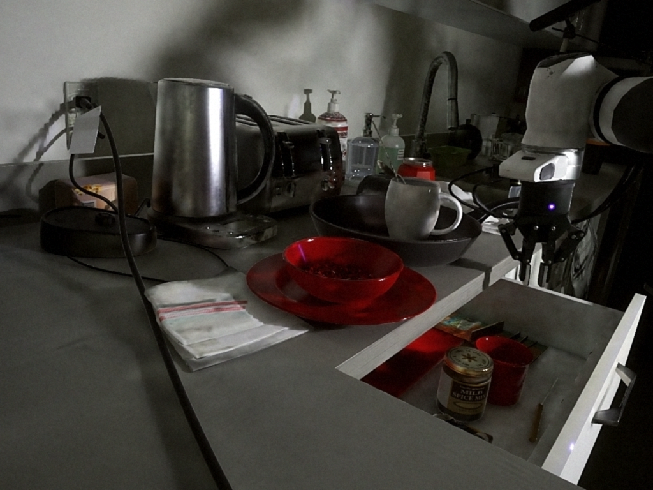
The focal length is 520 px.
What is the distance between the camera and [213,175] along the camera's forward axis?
0.903m

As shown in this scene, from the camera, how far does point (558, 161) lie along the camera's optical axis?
747 millimetres

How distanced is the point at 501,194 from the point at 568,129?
2.865 ft

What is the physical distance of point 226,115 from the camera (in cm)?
89.7

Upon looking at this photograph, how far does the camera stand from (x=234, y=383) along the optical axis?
504 mm

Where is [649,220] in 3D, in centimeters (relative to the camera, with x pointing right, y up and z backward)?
(152.8, 11.6, -245.6)

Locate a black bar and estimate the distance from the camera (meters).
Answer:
[569,11], 1.264 meters

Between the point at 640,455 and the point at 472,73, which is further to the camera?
the point at 472,73

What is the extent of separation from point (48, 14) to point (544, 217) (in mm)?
871

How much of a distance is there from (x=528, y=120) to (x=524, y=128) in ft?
6.463

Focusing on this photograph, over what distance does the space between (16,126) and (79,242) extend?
0.261 metres

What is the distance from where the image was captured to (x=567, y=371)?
945 millimetres

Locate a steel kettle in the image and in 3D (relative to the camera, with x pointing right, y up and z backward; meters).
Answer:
(186, 172), at (-0.239, 0.123, -0.886)

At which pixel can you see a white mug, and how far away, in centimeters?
(418,201), 91.4 centimeters

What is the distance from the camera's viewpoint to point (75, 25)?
2.939ft

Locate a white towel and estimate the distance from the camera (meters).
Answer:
(243,320), 0.607 meters

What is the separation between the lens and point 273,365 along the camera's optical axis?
1.769 feet

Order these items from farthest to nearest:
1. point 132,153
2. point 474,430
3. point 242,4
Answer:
1. point 242,4
2. point 132,153
3. point 474,430

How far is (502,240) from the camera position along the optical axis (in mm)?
1059

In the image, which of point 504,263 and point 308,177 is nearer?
point 504,263

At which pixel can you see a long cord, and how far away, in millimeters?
(210, 455), 396 millimeters

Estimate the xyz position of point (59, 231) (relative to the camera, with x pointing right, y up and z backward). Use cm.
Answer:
(-39.5, 2.0, -76.9)
